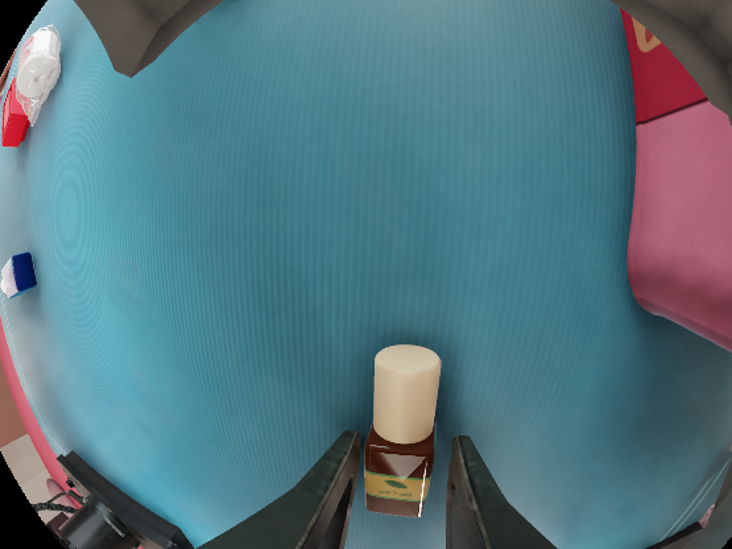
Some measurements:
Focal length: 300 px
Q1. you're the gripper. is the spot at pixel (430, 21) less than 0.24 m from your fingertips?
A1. Yes.

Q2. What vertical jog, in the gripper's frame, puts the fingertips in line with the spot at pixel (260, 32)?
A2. Up by 0.135 m.

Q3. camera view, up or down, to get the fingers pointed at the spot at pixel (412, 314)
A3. Up.

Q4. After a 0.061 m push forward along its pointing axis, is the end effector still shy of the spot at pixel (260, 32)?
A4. No.

